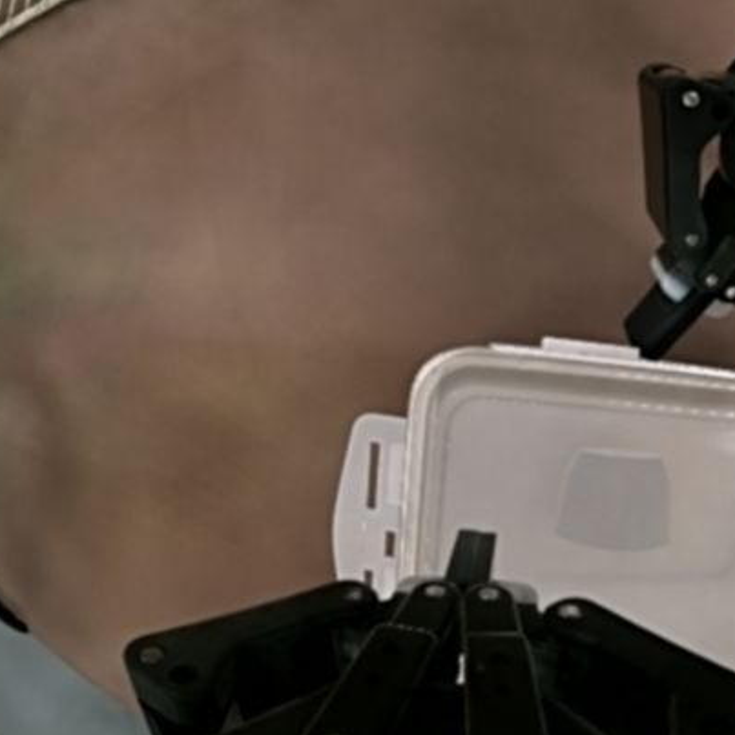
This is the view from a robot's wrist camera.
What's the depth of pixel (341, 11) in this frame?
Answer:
27.6cm.
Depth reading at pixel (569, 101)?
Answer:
Somewhere near 26.0cm.
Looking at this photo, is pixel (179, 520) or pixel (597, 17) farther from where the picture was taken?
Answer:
Pixel (179, 520), it's more distant.
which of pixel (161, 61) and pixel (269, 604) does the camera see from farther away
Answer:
Pixel (161, 61).
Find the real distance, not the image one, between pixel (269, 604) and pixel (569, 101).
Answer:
approx 28.8cm
